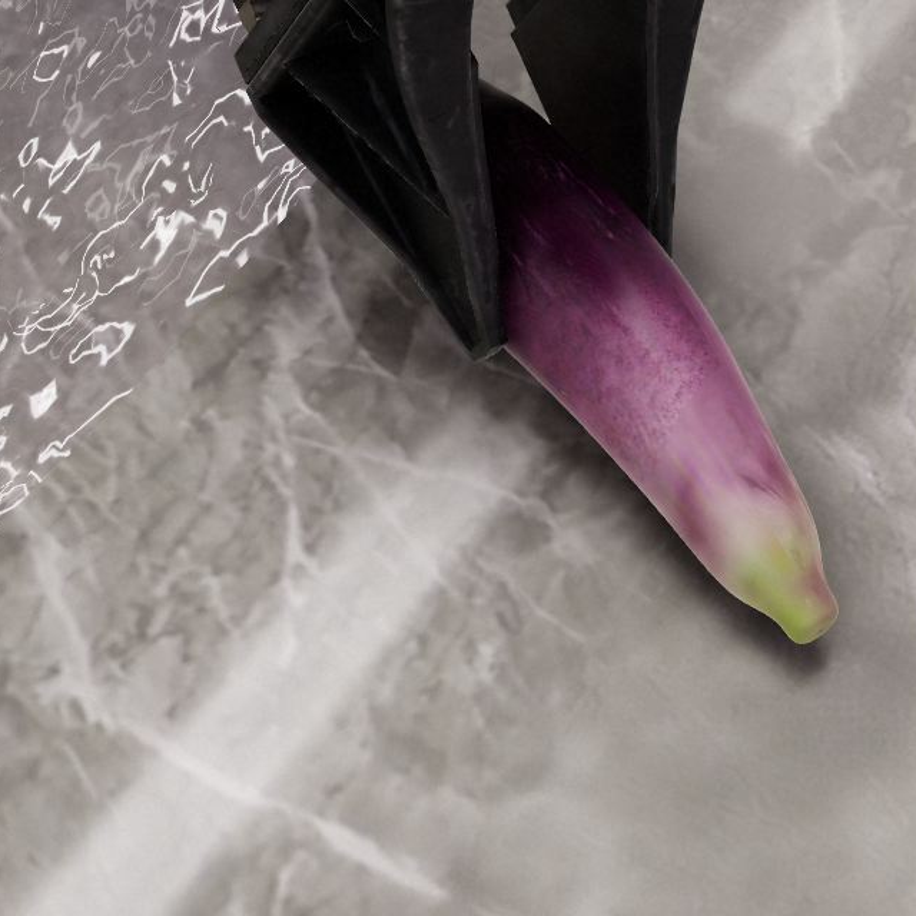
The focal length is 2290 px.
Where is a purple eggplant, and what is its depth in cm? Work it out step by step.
Position in the image: (563, 328)
Edges: (578, 421), (704, 307)
Apparent span = sqrt((704 - 578)^2 + (421 - 307)^2) = 170 px
Real span ≈ 3.8 cm
Distance from the camera = focal length * real span / apparent span = 2290 * 3.8 / 170 = 51.2 cm
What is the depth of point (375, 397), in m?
0.544
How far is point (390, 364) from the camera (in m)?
0.549
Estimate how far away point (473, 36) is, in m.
0.609
